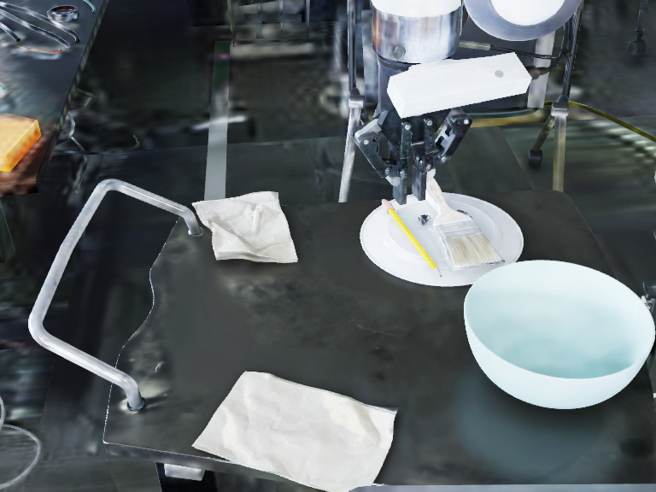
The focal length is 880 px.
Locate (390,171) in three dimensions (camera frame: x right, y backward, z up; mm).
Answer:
(67, -945, 80)

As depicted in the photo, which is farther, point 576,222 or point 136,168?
point 136,168

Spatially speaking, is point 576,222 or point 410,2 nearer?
point 410,2

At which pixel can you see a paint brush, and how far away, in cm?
[448, 229], 100.7 cm

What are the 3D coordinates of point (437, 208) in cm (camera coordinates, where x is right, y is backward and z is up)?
(13.1, -105.2, 4.4)

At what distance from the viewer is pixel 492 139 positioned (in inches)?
105.15

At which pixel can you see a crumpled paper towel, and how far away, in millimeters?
(248, 424), 799 millimeters

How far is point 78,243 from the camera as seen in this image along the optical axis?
89.55 inches

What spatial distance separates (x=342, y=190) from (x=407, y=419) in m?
1.252

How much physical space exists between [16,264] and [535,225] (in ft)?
5.086

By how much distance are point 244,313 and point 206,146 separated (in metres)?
1.811

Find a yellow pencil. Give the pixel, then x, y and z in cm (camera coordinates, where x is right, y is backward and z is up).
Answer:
(407, 231), at (9.1, -101.6, 1.6)

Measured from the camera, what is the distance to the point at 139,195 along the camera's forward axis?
3.334 ft

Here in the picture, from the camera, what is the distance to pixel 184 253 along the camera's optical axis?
40.48 inches

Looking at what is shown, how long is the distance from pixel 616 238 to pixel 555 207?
1233mm

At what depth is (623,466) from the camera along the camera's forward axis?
758 mm

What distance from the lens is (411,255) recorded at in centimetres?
99.2

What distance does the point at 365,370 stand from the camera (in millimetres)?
861

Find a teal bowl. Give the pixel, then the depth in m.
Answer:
[547,331], 0.893 m

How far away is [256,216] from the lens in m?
1.069

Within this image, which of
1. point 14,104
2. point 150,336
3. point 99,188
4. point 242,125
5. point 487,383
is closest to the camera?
point 487,383
